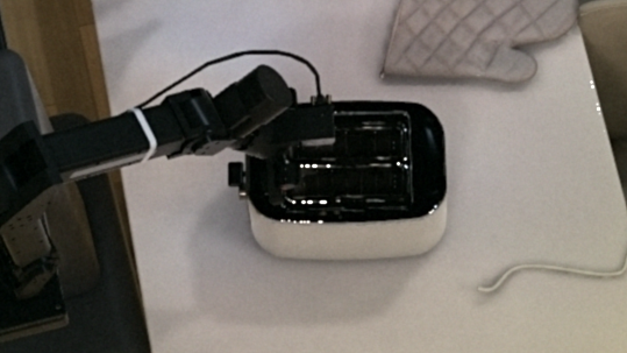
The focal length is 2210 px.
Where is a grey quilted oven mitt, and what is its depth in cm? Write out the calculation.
Pixel: (457, 26)
Edge pixels: (394, 19), (571, 28)
Apparent size = sqrt((571 - 394)**2 + (28 - 19)**2) = 177 px
Physical size ~ 25.7 cm
Depth = focal length * physical size / apparent size = 2210 * 25.7 / 177 = 320.9 cm
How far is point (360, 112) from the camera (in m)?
3.03
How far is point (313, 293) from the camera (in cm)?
312.6
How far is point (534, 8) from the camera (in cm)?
322.8
